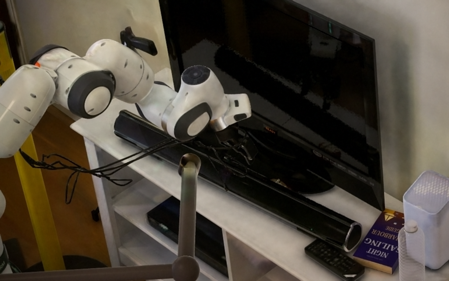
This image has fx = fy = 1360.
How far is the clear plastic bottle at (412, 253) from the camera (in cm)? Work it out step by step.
Actual span ≈ 6.0 cm
Opposite edges: (398, 254), (424, 253)
Span in pixels = √((424 − 398)² + (254 − 253)²) = 26 px
Depth = focal length × actual span / span in pixels = 1360 × 6.0 / 26 = 313.8 cm
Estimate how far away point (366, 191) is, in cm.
339.3
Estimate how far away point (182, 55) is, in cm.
374.4
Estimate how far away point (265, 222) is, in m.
3.460
